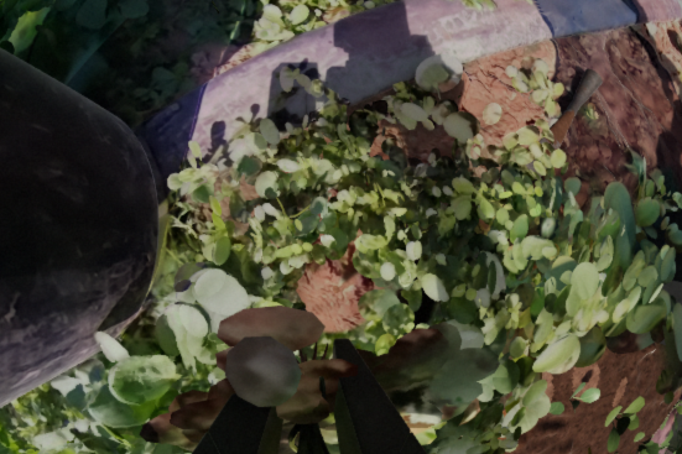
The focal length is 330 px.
[request] How much more forward travel do the fingers need to be level with the leafy plant seen at (x=582, y=280)? Answer in inches. Answer in a sentence.
[reply] The forward distance from the fingertips along the approach axis to the leafy plant seen at (x=582, y=280) is 3.1 inches.
[request] how much to nudge the hand left or right for the leafy plant seen at (x=582, y=280)
Answer in inches. Answer in a sentence.
[reply] The lateral offset of the leafy plant seen at (x=582, y=280) from the gripper fingertips is 7.6 inches right.
